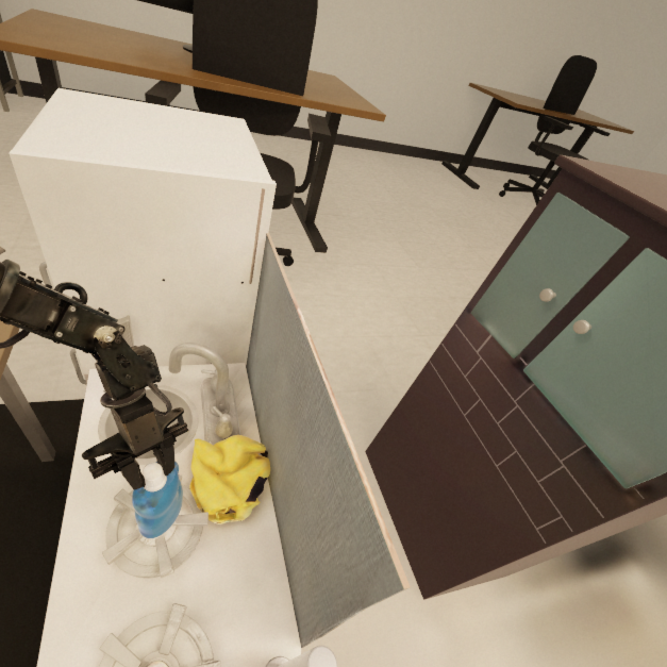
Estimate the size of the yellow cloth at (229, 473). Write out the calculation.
Physical size ≈ 12.3 cm
Edge pixels: (229, 437), (229, 521)
Size in the image = 521 − 437 = 84 px
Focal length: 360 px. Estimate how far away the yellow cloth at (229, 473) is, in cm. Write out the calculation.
Distance from the camera = focal length × physical size ÷ size in the image = 360 × 12.3 ÷ 84 = 52.7 cm
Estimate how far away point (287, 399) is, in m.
0.469
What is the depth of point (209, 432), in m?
0.615
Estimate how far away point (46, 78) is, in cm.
152.8
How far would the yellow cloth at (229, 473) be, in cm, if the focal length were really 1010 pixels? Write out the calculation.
Distance from the camera = focal length × physical size ÷ size in the image = 1010 × 12.3 ÷ 84 = 147.9 cm
